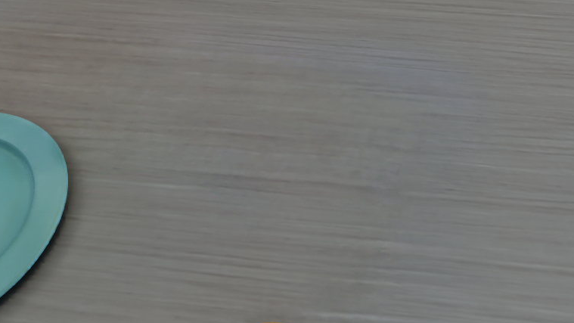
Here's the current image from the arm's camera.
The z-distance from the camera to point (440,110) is 44.6 centimetres.
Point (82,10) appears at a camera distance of 55.6 centimetres.
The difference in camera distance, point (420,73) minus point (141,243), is 12.3 centimetres.
